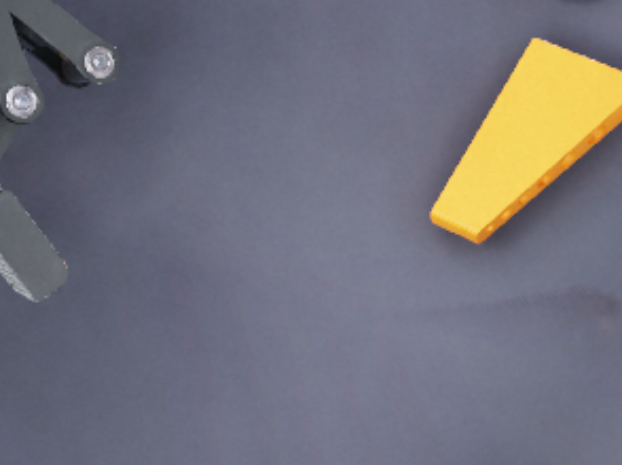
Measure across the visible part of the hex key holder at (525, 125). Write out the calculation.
Physical span ≈ 5.2 cm
Edge pixels: (492, 232), (594, 59)
Span in pixels = √((594 − 492)² + (232 − 59)²) = 201 px
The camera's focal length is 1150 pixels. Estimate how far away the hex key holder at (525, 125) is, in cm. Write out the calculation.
Depth = focal length × physical span / span in pixels = 1150 × 5.2 / 201 = 29.8 cm
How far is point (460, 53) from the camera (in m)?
0.32
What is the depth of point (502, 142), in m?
0.29
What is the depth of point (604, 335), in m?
0.28
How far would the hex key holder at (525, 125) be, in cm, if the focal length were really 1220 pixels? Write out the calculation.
Depth = focal length × physical span / span in pixels = 1220 × 5.2 / 201 = 31.6 cm
